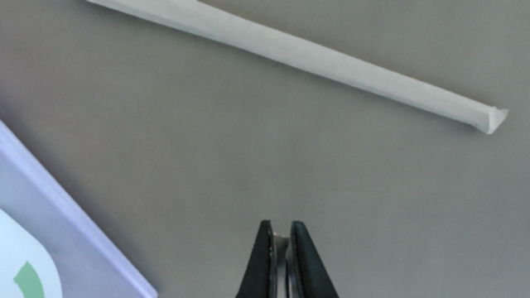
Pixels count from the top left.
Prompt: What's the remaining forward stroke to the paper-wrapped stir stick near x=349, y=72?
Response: Approx. 1 inch

